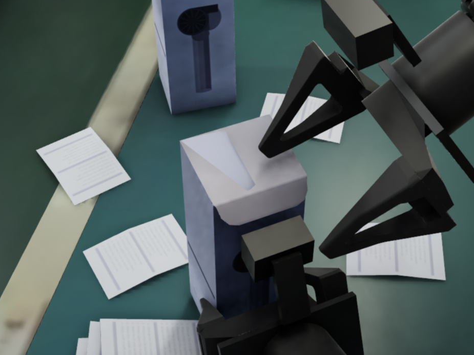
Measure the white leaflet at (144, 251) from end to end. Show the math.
Actual size ≈ 8.4 cm
Edges: (95, 275), (184, 233)
Size in the image = sqrt((184 - 95)^2 + (275 - 233)^2) = 98 px
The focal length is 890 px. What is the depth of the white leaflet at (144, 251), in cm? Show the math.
Distance = focal length * actual size / size in the image = 890 * 8.4 / 98 = 76.3 cm
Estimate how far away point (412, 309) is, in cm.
73.9
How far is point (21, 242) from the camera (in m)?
0.781
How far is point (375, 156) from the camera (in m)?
0.867
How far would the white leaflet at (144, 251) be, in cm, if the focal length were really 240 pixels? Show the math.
Distance = focal length * actual size / size in the image = 240 * 8.4 / 98 = 20.6 cm
